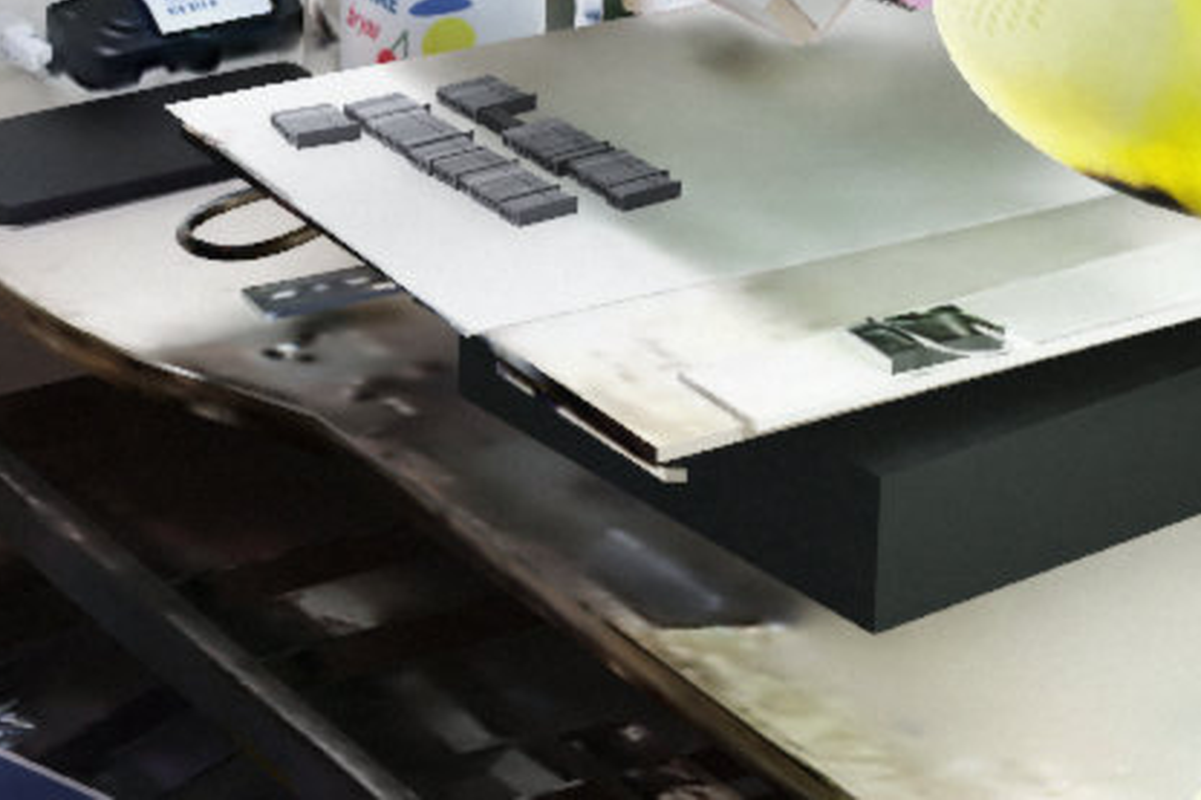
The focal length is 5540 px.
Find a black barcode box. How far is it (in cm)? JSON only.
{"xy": [191, 33], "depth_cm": 219.7}
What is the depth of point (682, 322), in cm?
176.4
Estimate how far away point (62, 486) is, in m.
2.138
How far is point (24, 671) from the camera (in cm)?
216.7
